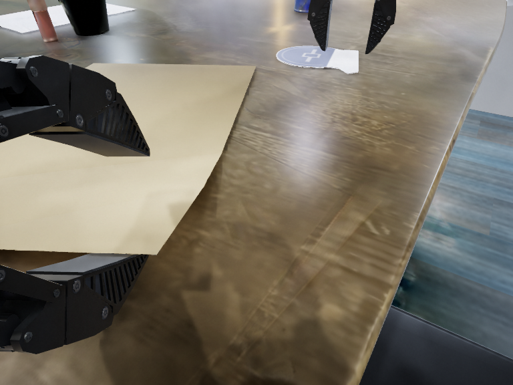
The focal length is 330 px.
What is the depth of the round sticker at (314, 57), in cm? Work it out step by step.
Physical size: about 12.8 cm
Opposite edges: (276, 53), (358, 62)
Size in pixels = sqrt((358 - 276)^2 + (62 - 53)^2) = 82 px
Distance from the camera = focal length * physical size / size in pixels = 330 * 12.8 / 82 = 51.5 cm
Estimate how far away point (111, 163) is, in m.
0.287
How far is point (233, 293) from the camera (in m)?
0.190
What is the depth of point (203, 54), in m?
0.541
